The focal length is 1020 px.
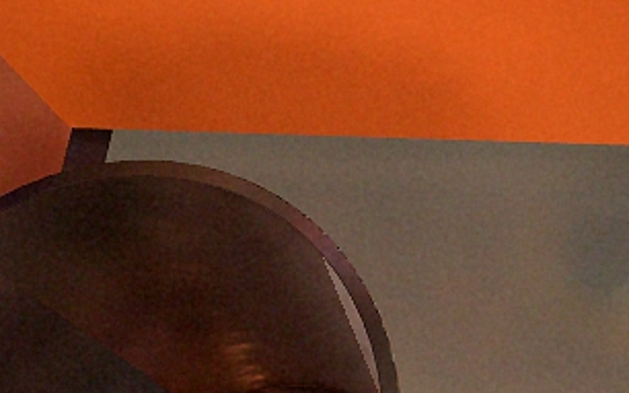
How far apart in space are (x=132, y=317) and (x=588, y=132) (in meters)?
0.293

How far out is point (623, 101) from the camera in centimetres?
58.4

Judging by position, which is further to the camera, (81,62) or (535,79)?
(81,62)

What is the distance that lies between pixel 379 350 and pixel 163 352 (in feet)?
0.823

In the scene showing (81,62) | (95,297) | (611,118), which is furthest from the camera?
(81,62)

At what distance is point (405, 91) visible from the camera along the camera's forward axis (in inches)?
24.22

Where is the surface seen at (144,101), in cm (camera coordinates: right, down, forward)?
(-10.7, -6.0, 68.2)

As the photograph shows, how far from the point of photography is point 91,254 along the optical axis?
525mm

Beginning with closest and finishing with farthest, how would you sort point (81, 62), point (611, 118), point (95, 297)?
1. point (95, 297)
2. point (611, 118)
3. point (81, 62)

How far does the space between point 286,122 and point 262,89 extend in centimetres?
4.1

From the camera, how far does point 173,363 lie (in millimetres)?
641

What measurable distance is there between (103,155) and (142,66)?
0.670ft

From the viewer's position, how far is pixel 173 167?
1.526 feet

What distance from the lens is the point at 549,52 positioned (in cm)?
55.2

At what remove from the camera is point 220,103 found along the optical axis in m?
0.668

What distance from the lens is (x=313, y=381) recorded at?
699 mm

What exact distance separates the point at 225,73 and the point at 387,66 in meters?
0.101

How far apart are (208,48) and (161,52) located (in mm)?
31

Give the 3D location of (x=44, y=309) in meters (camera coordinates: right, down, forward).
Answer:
(-0.136, 0.058, 0.540)

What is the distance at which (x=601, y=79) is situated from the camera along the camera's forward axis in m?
0.567

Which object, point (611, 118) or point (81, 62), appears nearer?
point (611, 118)

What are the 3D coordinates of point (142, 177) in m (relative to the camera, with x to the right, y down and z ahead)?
(-0.075, -0.008, 0.470)
